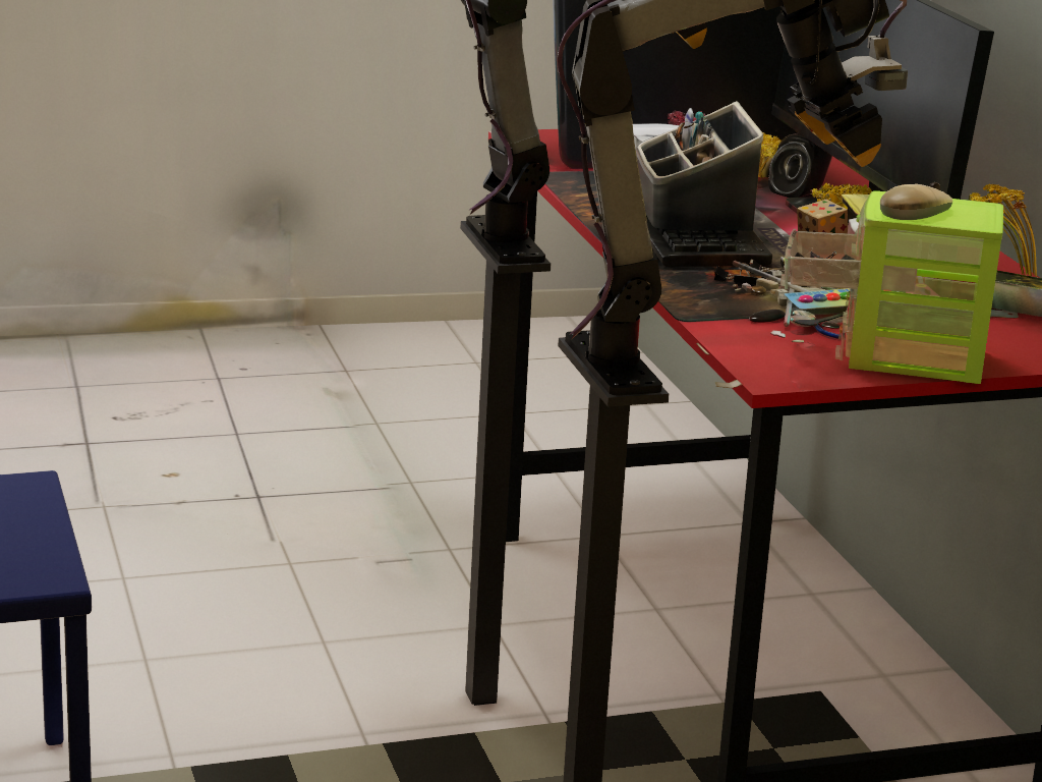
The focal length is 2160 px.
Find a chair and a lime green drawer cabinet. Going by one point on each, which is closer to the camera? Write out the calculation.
Chair: at (40, 518), depth: about 301.3 cm
Lime green drawer cabinet: at (948, 244), depth: about 273.2 cm
Depths: 273.2 < 301.3
Closer to the camera: lime green drawer cabinet
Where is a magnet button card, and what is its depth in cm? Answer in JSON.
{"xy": [810, 300], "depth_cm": 298.8}
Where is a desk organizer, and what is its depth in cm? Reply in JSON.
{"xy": [667, 177], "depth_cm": 318.0}
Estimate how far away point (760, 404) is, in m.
2.71
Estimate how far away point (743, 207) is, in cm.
321.2
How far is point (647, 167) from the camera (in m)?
3.25
